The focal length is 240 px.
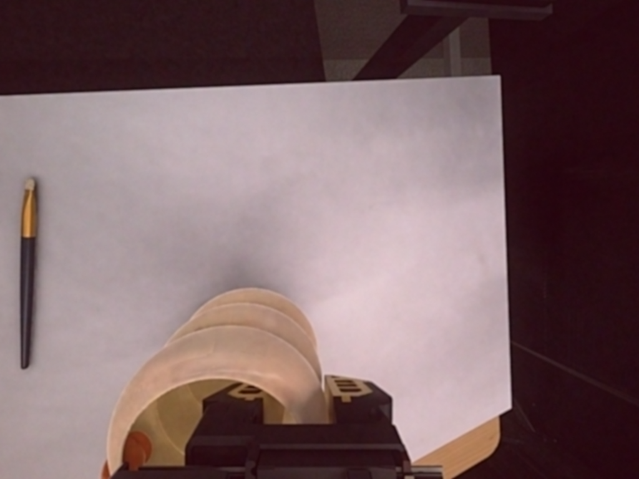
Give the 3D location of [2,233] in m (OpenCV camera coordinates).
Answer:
(-0.242, -0.005, 0.187)

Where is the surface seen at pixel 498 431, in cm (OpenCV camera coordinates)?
(31.2, 33.6, 42.8)

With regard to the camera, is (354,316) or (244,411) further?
(354,316)

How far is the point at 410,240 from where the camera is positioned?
0.988ft

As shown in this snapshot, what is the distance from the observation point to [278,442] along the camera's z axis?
0.253ft

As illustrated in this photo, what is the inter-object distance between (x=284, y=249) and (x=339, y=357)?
146 mm

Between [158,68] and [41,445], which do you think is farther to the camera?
[158,68]

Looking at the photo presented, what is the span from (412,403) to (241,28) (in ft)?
1.977

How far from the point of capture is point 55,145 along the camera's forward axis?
19.1cm

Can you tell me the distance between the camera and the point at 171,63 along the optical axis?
0.355 metres

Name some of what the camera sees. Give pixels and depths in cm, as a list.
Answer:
- black brush [31, 222]: 18.7 cm

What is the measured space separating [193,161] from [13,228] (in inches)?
5.56

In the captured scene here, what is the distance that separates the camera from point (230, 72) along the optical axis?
0.379m

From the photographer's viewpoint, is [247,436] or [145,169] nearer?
[247,436]

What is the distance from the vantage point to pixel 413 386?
0.331 metres

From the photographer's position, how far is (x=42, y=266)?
19.7cm

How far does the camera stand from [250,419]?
87 mm

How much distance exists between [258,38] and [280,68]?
5.0 centimetres
